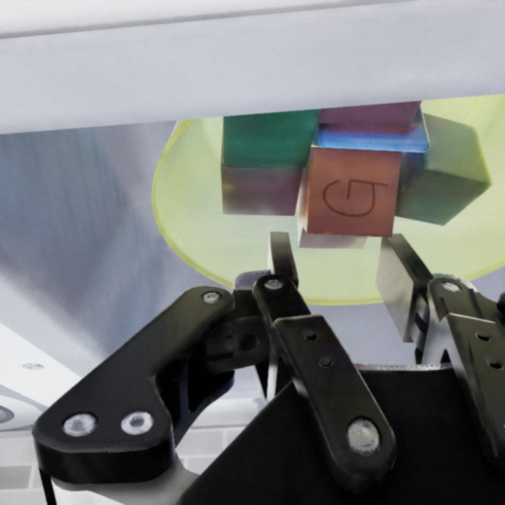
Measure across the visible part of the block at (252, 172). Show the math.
Physical size ~ 2.5 cm
Endpoints: (220, 171), (301, 176)
Size in pixels = sqrt((301 - 220)**2 + (176 - 171)**2) = 81 px
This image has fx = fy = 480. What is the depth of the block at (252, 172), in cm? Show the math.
Distance = focal length * physical size / size in pixels = 480 * 2.5 / 81 = 14.8 cm
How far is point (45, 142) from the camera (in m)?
0.125
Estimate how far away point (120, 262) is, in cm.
17.9
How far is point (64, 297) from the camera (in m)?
0.131
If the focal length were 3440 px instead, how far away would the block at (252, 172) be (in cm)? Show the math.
Distance = focal length * physical size / size in pixels = 3440 * 2.5 / 81 = 106.2 cm
